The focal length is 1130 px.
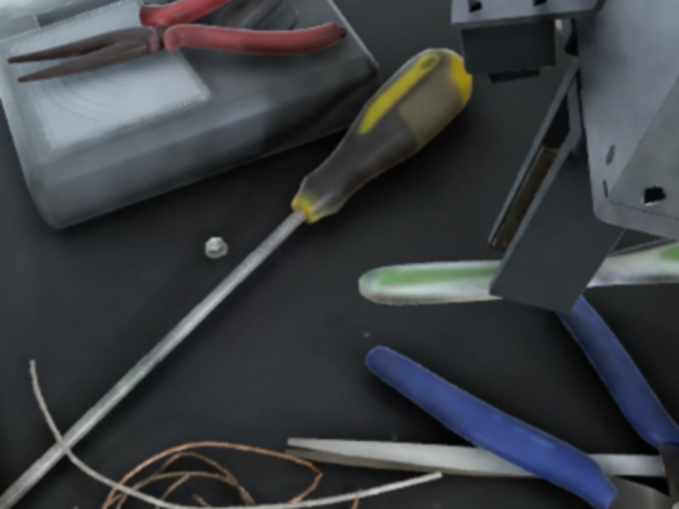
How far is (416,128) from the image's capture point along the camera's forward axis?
1.555 feet

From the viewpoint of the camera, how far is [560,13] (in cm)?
27.9

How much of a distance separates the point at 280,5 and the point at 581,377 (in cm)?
22.8

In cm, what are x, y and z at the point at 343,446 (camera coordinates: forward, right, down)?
(38.2, 0.1, 6.5)

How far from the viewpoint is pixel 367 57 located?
0.491 m

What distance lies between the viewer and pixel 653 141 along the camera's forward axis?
228mm

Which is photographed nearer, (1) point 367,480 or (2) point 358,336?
(1) point 367,480

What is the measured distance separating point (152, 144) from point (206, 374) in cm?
10.9

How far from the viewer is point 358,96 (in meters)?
0.496

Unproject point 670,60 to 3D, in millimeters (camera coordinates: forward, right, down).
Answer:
(223, 65, -38)

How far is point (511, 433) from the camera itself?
0.374m

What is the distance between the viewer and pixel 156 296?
0.452 m

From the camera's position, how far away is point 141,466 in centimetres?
38.7

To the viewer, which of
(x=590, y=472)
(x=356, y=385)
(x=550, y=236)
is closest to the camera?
(x=550, y=236)

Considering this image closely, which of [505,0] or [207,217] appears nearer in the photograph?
[505,0]

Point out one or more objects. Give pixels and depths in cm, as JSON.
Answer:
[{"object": "blue handled pliers", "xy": [461, 414], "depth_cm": 38.1}, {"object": "yellow black screwdriver", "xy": [403, 128], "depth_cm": 47.1}, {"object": "white green toothbrush", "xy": [401, 280], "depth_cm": 36.9}, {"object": "metal tweezers", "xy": [340, 450], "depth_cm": 38.2}, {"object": "red handled pliers", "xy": [164, 34], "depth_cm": 50.0}]

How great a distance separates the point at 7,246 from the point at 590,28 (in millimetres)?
294

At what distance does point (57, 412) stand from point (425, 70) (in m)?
0.209
